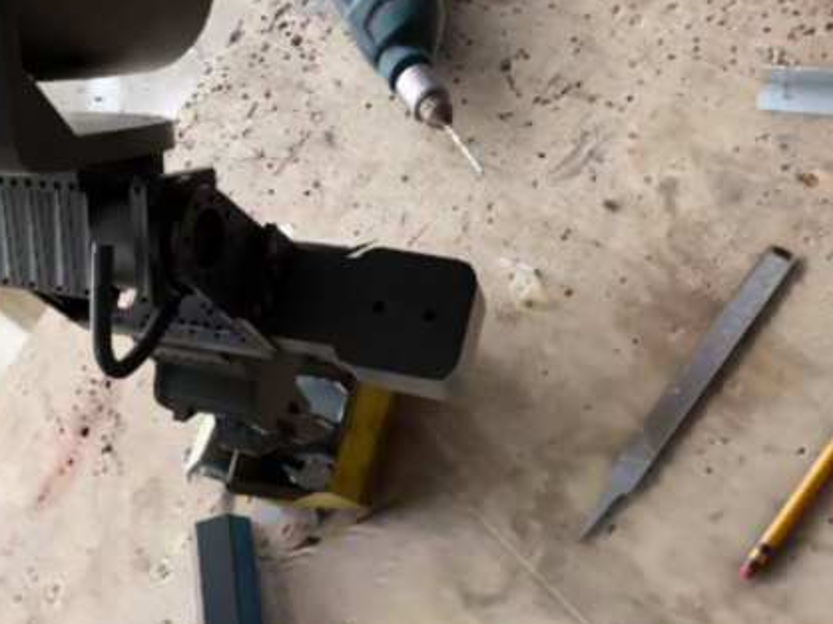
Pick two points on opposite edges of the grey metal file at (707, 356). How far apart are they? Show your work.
True span ≈ 19.2 cm
Edge pixels: (577, 542), (784, 249)
Apparent span = sqrt((784 - 577)^2 + (542 - 249)^2) = 359 px
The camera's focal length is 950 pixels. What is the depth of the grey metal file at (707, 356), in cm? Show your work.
Depth = focal length * true span / apparent span = 950 * 19.2 / 359 = 50.8 cm
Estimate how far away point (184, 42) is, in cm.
33.8
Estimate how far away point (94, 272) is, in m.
0.308
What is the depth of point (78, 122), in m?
0.319
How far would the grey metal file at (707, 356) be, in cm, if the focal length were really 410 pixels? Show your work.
Depth = focal length * true span / apparent span = 410 * 19.2 / 359 = 21.9 cm
